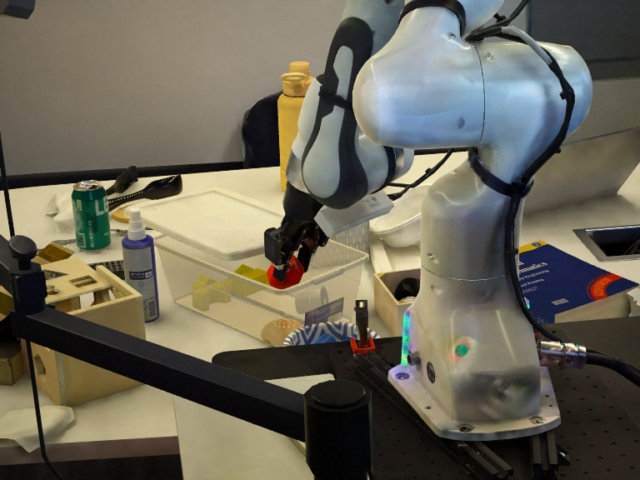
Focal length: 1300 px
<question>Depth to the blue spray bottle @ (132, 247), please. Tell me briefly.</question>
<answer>2.06 m, roughly.</answer>
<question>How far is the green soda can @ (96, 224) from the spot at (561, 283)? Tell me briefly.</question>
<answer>Best guess: 0.85 m.</answer>
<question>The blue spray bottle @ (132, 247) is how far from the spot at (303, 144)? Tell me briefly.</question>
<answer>Best guess: 0.36 m.</answer>
